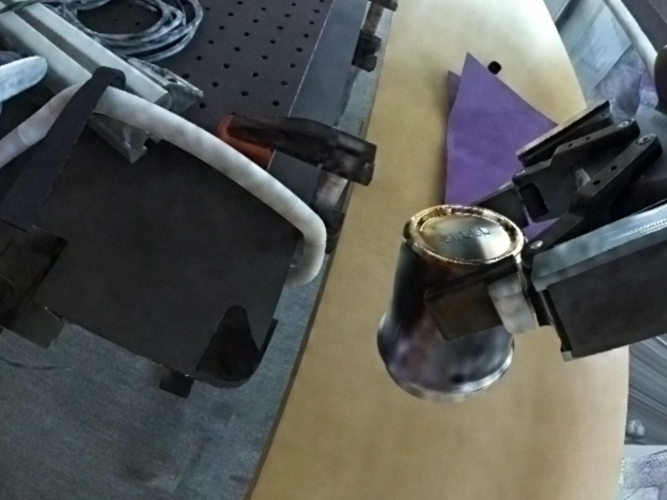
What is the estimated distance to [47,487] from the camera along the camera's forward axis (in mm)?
704

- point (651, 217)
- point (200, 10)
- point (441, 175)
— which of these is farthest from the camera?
point (441, 175)

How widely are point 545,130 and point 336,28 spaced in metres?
0.403

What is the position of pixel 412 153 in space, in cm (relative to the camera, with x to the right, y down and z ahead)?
(9.8, -11.4, 46.6)

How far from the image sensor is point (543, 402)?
384mm

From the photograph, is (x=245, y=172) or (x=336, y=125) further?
(x=336, y=125)

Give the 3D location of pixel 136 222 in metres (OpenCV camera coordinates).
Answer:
(-0.126, -0.015, 0.230)

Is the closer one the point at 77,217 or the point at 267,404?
the point at 77,217

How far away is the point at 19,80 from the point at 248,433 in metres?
0.962

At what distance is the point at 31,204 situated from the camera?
129 millimetres

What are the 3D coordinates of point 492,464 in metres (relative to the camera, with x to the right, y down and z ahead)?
(0.165, 0.216, 0.341)

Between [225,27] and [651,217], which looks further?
[225,27]

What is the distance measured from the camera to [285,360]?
1048 millimetres

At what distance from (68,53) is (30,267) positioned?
16.2 cm

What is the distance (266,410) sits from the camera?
979mm

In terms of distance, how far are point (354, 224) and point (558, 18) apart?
1413mm

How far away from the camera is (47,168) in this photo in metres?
0.138

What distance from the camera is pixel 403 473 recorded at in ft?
1.037

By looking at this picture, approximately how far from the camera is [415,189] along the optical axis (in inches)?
17.45

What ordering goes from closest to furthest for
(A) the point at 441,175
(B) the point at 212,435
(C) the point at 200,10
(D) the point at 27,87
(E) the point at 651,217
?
(E) the point at 651,217, (D) the point at 27,87, (C) the point at 200,10, (A) the point at 441,175, (B) the point at 212,435

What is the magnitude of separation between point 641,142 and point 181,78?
287mm

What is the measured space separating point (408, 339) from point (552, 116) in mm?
638

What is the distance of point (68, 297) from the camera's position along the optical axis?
0.199m
